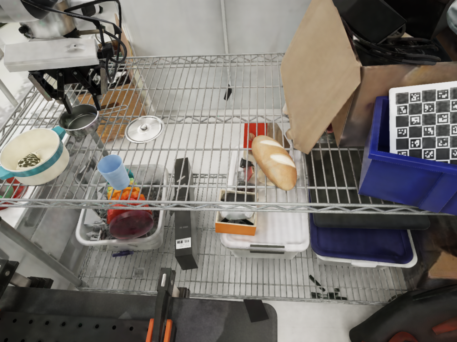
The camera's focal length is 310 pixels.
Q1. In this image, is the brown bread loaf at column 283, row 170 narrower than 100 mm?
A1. yes

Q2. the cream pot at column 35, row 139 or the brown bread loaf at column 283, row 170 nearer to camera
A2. the brown bread loaf

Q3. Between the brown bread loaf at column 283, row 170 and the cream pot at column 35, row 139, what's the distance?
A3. roughly 572 mm

